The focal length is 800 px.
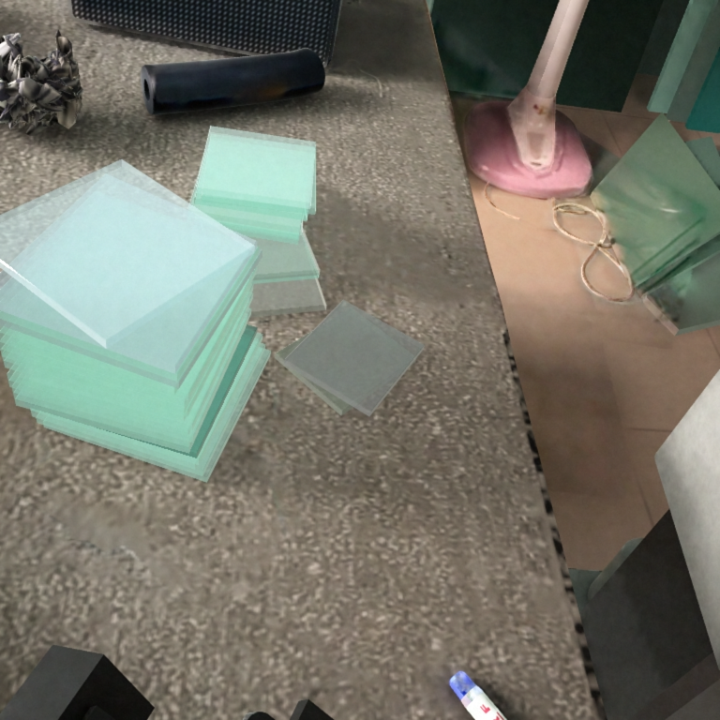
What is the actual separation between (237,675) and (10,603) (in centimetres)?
10.7

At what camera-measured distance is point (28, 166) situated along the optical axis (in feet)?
1.86

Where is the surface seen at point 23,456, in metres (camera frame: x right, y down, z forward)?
(-0.173, 0.049, 0.411)

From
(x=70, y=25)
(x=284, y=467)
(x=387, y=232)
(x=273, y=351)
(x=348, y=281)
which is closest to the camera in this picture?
(x=284, y=467)

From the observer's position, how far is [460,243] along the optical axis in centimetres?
59.2

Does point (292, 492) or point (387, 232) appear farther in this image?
point (387, 232)

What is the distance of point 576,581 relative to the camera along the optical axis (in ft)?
3.38

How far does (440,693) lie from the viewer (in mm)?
366

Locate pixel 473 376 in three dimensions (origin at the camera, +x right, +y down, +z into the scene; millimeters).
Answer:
(72, 10, 503)

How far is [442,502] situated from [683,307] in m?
1.54

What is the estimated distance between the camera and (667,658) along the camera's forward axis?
544mm

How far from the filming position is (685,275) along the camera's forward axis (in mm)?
1887

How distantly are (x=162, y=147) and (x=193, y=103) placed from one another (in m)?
0.05

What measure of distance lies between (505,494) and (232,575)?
0.16 m

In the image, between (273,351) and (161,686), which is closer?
(161,686)

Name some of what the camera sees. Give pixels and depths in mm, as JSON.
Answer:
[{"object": "glass plate", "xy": [202, 397], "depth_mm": 391}, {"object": "black curved cylinder", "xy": [165, 86], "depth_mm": 610}, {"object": "crumpled ball", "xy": [37, 84], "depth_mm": 549}, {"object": "large glass square", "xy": [138, 237], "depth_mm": 383}]

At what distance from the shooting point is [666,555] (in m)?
0.56

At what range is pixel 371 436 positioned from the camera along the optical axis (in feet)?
1.50
